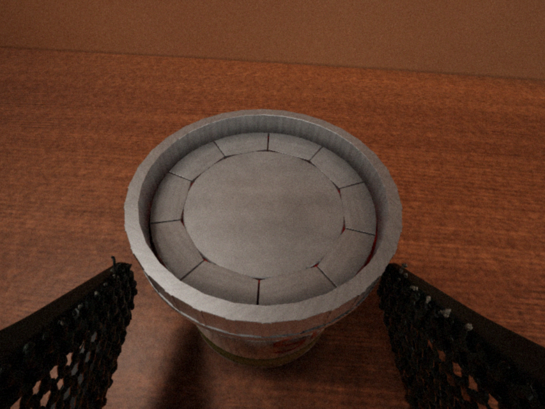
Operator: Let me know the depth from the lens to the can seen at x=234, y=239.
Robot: 80 mm
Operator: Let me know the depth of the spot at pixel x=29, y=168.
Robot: 181 mm
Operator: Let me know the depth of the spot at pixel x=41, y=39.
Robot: 271 mm
